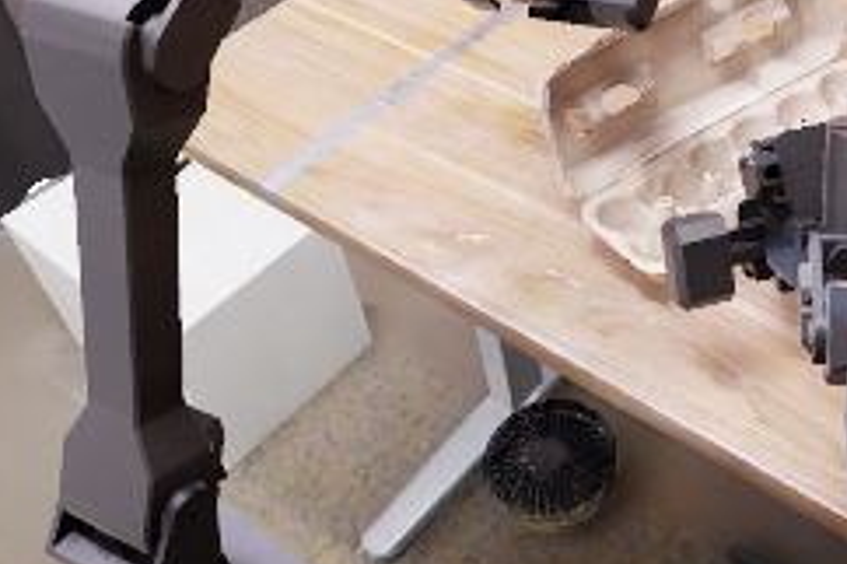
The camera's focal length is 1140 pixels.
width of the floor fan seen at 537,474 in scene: 0.2 metres
